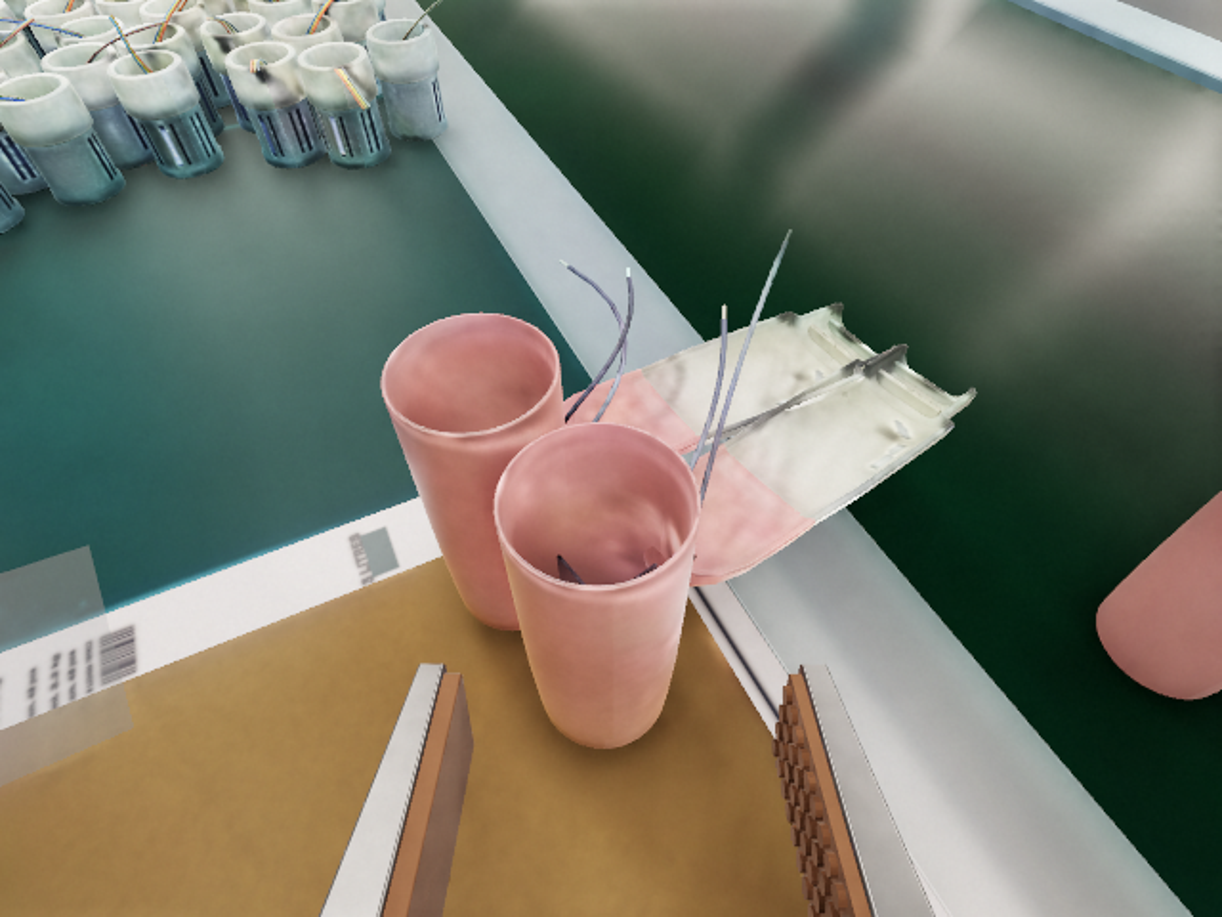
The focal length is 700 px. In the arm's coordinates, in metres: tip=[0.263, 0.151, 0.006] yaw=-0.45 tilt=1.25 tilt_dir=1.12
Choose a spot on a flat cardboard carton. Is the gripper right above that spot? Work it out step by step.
Flat cardboard carton: at (260, 591)
Going straight down, the gripper lands at: (619, 792)
Error right in the image ≈ -0.114 m
Error up in the image ≈ 0.059 m
Image right, in the arm's axes = (cos(yaw), sin(yaw)) = (cos(-0.45), sin(-0.45)) = (0.900, -0.435)
Image up, in the arm's axes = (-sin(yaw), cos(yaw)) = (0.435, 0.900)
Move = error right × image right + error up × image up = -0.114 × (0.900, -0.435) + 0.059 × (0.435, 0.900) = (-0.077, 0.103) m
New position = tip + move = (0.263, 0.151) + (-0.077, 0.103) = (0.186, 0.254) m
Length of the move = √((-0.077)² + 0.103²) = 0.129 m
Lined up (within 0.02 m)? 0.129 ≥ 0.02, so no
